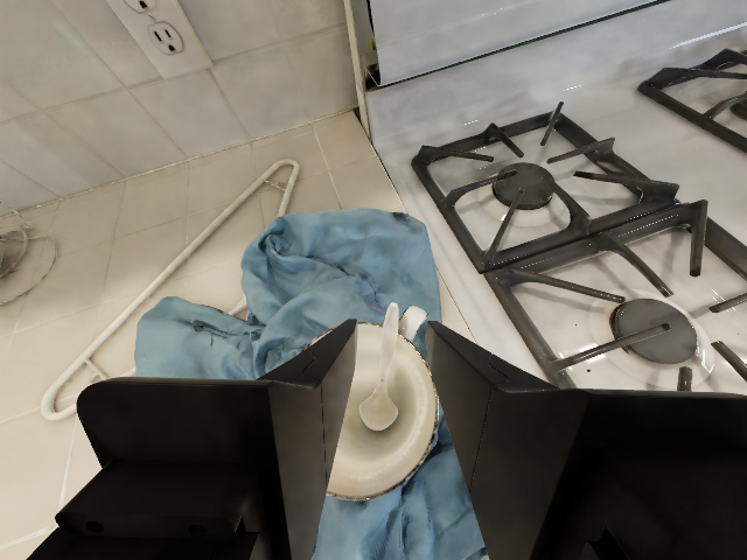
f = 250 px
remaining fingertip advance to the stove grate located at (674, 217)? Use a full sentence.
The remaining forward travel before the fingers are even with the stove grate located at (674, 217) is 20.6 cm.
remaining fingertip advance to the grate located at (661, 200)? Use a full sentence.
The remaining forward travel before the fingers are even with the grate located at (661, 200) is 22.4 cm.
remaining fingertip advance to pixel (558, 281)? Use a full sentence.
The remaining forward travel before the fingers are even with pixel (558, 281) is 14.1 cm.
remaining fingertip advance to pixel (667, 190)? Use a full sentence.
The remaining forward travel before the fingers are even with pixel (667, 190) is 21.8 cm.
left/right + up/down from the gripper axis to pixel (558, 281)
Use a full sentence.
In gripper coordinates, pointing the fingers straight at pixel (558, 281) calls for a shift of 17.5 cm right and 2.4 cm down.
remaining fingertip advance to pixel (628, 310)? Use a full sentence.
The remaining forward travel before the fingers are even with pixel (628, 310) is 14.3 cm.
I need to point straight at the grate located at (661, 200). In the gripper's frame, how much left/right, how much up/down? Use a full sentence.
The alignment correction needed for the grate located at (661, 200) in the gripper frame is 33.7 cm right and 5.3 cm up.
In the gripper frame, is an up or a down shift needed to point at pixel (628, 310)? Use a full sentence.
In the end effector's frame, pointing straight at pixel (628, 310) requires the gripper to move down.
